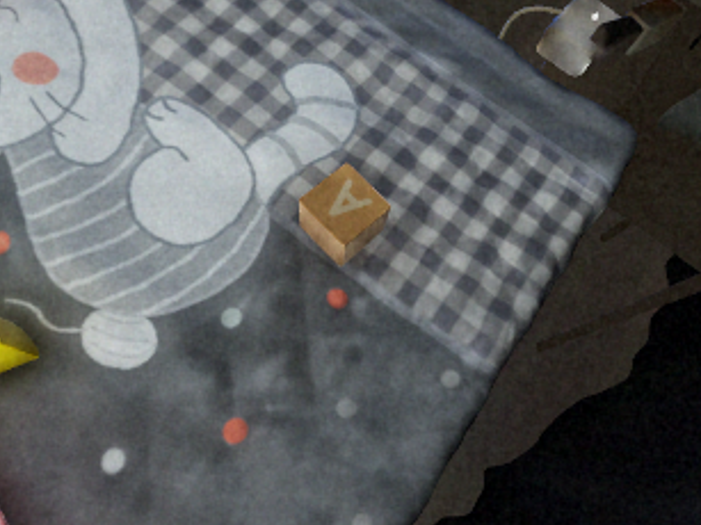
Comparing the wooden brown cube near (x=341, y=202) and point (x=83, y=33), the smaller distance from the camera belongs to the wooden brown cube near (x=341, y=202).
The direct distance between the wooden brown cube near (x=341, y=202) and point (x=67, y=142) works out to 13.2 cm.
Straight-line distance, point (x=512, y=199) to point (x=348, y=245): 9.9 cm.
Looking through the camera, point (x=195, y=313) is about 22.3 cm away.
The camera's distance to point (x=348, y=245) comes out to 21.4 cm.
